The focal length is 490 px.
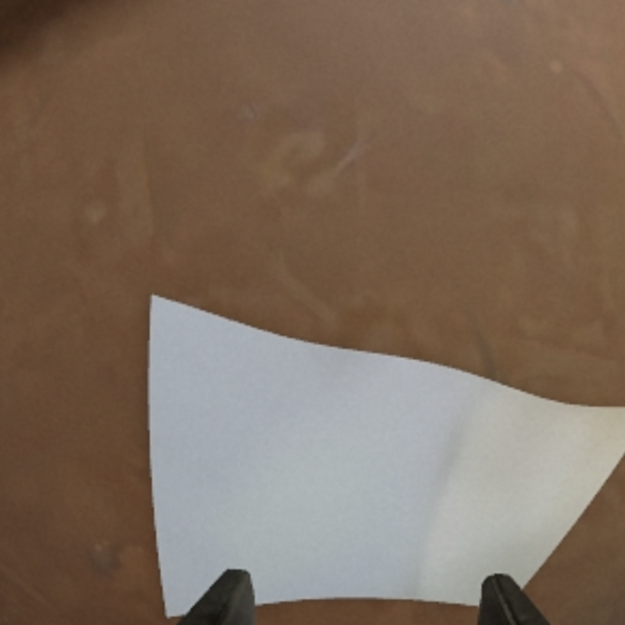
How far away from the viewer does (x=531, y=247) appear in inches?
6.23

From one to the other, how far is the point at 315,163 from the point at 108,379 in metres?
0.112

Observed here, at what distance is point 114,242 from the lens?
175 mm

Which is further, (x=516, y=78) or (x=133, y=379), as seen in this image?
(x=133, y=379)

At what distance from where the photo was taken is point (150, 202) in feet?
0.563

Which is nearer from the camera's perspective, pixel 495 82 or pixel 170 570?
pixel 495 82

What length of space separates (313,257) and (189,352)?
2.20 inches

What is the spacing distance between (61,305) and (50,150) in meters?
0.061

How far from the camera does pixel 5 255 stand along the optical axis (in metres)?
0.182

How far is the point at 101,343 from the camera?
0.595 ft

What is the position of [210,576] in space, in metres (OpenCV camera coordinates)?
(-0.048, 0.111, 0.190)

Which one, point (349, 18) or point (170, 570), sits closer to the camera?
point (349, 18)

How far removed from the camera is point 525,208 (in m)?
0.157

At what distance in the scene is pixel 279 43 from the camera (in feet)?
0.521

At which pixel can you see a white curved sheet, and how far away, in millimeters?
[294, 484], 178 millimeters

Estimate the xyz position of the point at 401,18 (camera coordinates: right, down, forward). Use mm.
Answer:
(27, -105, 153)

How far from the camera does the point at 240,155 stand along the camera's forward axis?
166mm

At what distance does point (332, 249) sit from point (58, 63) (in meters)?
0.139
